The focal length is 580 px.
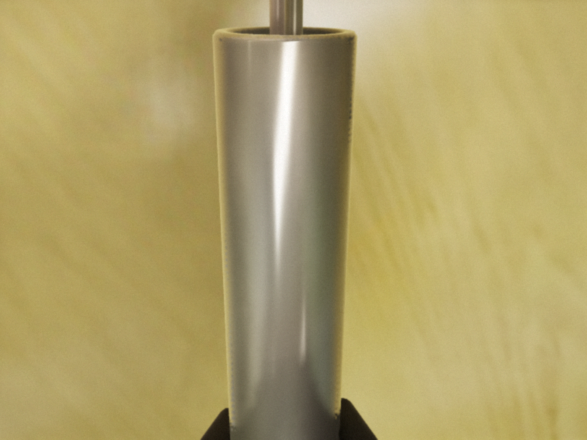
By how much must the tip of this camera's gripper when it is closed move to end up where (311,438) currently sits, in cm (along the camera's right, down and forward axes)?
(0.4, -0.8, -2.5)

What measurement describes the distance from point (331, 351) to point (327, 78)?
38 millimetres

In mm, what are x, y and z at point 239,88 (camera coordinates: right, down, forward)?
(-6, -15, 67)

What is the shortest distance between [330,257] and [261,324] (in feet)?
0.04

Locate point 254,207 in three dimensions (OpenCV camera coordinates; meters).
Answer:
(-0.005, -0.002, 0.071)

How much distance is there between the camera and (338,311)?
80 mm

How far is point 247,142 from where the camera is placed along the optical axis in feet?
0.23

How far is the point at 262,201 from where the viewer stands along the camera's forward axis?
7.0 cm

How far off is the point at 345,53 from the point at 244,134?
1.5 cm

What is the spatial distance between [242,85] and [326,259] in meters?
0.02

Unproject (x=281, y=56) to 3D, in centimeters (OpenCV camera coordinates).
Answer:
(-0.1, -1.8, 6.4)

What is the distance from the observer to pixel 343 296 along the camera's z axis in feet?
0.27

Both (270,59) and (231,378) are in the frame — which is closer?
(270,59)

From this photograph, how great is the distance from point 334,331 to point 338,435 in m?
0.02

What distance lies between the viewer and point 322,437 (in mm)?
86

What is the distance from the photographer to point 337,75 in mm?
67

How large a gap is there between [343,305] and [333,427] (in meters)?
0.02

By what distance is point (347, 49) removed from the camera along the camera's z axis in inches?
2.64

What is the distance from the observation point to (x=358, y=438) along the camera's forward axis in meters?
0.09

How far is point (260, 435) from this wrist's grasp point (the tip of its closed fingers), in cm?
2.8

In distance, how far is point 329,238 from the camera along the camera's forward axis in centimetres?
7.4
